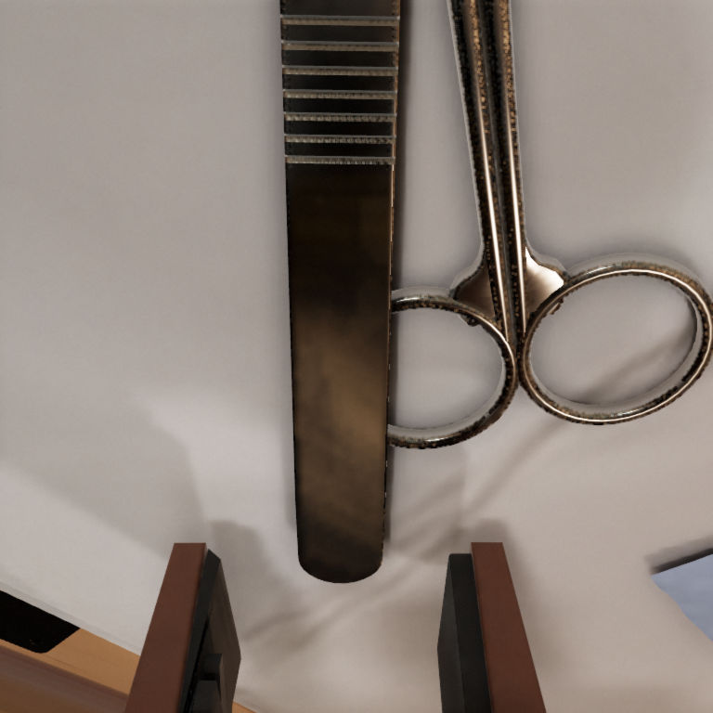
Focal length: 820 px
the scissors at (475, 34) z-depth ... 0.07 m
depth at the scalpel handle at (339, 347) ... 0.09 m
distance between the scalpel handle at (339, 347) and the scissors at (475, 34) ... 0.04 m
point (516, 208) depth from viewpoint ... 0.08 m
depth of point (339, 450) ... 0.11 m
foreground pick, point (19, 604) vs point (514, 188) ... point (514, 188)
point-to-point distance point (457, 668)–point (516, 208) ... 0.06 m
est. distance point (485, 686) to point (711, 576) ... 0.05 m
